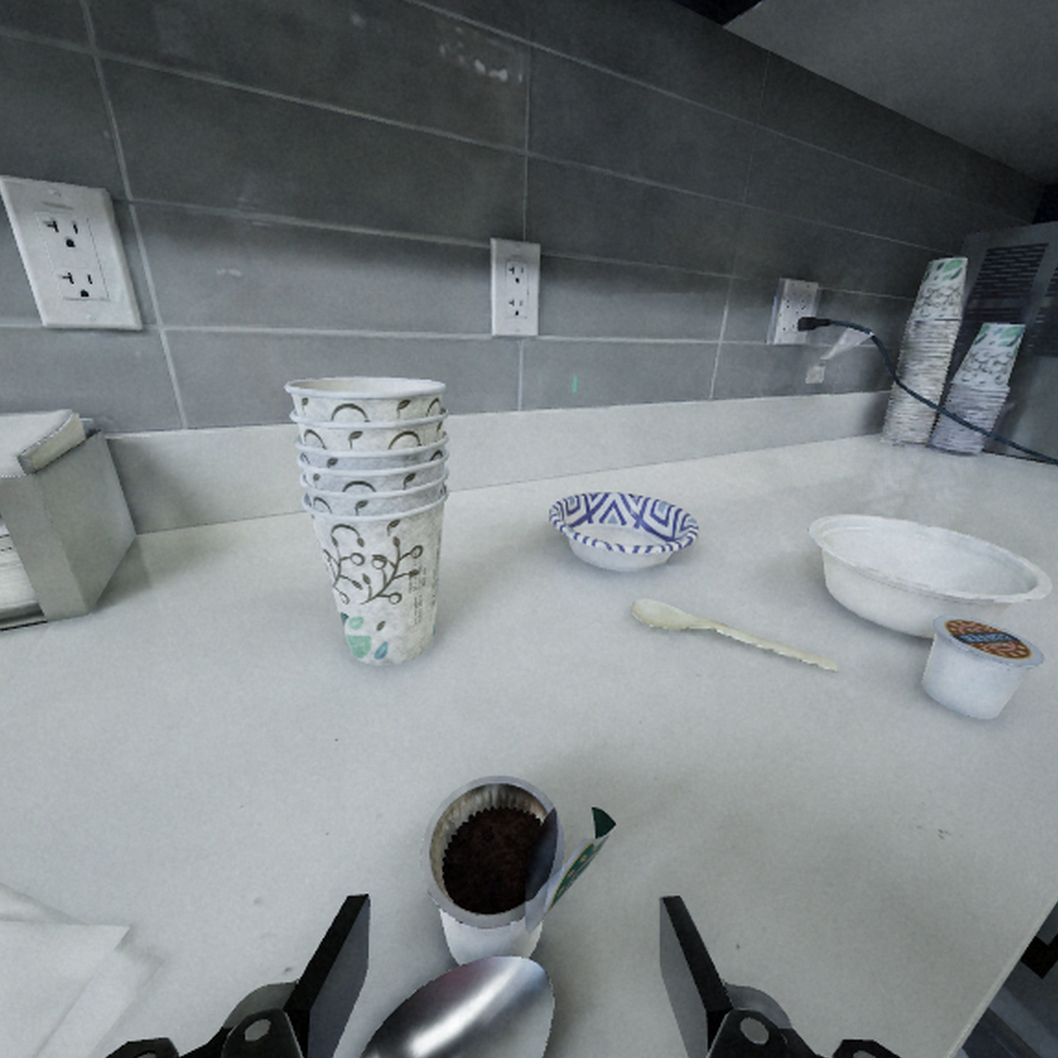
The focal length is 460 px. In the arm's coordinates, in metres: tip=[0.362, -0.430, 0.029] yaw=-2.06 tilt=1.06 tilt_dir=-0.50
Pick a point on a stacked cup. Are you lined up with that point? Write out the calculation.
Stacked cup: at (338, 400)
Spot straight below the gripper: (514, 909)
Gap right in the image ≈ -0.098 m
Gap up in the image ≈ 0.147 m
Image right, in the arm's axes = (cos(yaw), sin(yaw)) = (cos(-2.06), sin(-2.06)) = (-0.470, -0.883)
Image up, in the arm's axes = (-sin(yaw), cos(yaw)) = (0.883, -0.470)
Move = gap right · image right + gap up · image up = -0.098 · (-0.470, -0.883) + 0.147 · (0.883, -0.470) = (0.176, 0.017) m
New position = tip + move = (0.362, -0.430) + (0.176, 0.017) = (0.538, -0.413) m
Length of the move = √(0.176² + 0.017²) = 0.177 m
Lined up (within 0.02 m)? 0.177 ≥ 0.02, so no
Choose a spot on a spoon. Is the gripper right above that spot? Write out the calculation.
Spoon: at (653, 616)
Spot straight below the gripper: (514, 909)
Gap right in the image ≈ 0.104 m
Gap up in the image ≈ 0.223 m
Image right, in the arm's axes = (cos(yaw), sin(yaw)) = (cos(-2.06), sin(-2.06)) = (-0.470, -0.883)
Image up, in the arm's axes = (-sin(yaw), cos(yaw)) = (0.883, -0.470)
Move = gap right · image right + gap up · image up = 0.104 · (-0.470, -0.883) + 0.223 · (0.883, -0.470) = (0.148, -0.197) m
New position = tip + move = (0.362, -0.430) + (0.148, -0.197) = (0.510, -0.627) m
Length of the move = √(0.148² + (-0.197)²) = 0.246 m
Lined up (within 0.02 m)? 0.246 ≥ 0.02, so no
